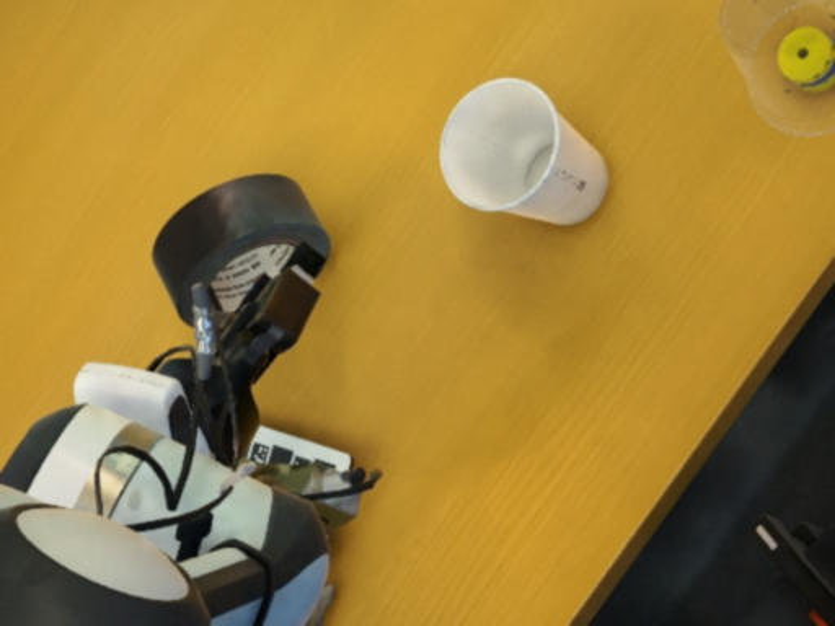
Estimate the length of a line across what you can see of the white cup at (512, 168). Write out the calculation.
Real span: about 8.6 cm
Edges: (471, 206), (566, 120)
Apparent span = sqrt((566 - 471)^2 + (206 - 120)^2) = 128 px
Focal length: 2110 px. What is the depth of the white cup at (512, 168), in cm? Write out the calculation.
Distance = focal length * real span / apparent span = 2110 * 8.6 / 128 = 141.8 cm
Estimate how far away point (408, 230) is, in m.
1.54
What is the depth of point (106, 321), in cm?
166.7
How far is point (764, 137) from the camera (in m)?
1.42
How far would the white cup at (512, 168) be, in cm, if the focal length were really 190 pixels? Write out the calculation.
Distance = focal length * real span / apparent span = 190 * 8.6 / 128 = 12.8 cm
